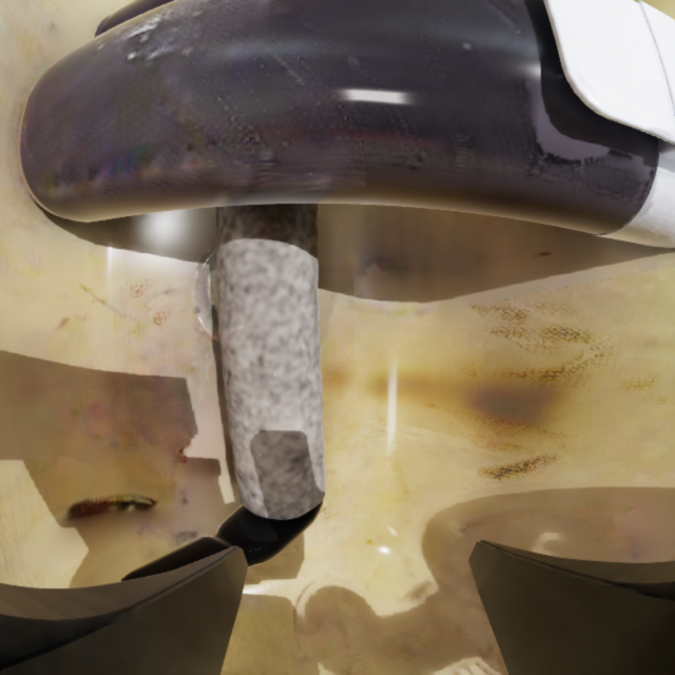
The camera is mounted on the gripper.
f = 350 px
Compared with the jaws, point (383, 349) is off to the right.
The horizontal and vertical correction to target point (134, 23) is 82 mm left and 180 mm up.
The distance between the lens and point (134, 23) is 74 mm.
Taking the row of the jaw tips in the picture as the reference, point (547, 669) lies below it.
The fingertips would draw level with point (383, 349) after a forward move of 171 mm.
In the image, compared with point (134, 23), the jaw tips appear lower.
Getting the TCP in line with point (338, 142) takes 7 mm left and 119 mm up.
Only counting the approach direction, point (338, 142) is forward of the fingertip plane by 39 mm.
